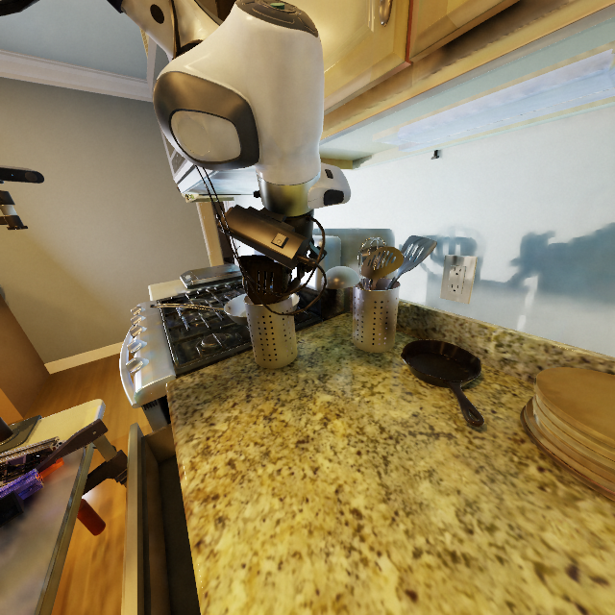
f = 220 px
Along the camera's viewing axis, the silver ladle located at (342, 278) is 49 centimetres out.
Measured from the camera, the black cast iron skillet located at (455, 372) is 51 centimetres away.
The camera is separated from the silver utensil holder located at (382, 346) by 60 centimetres.
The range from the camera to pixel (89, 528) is 44 centimetres.
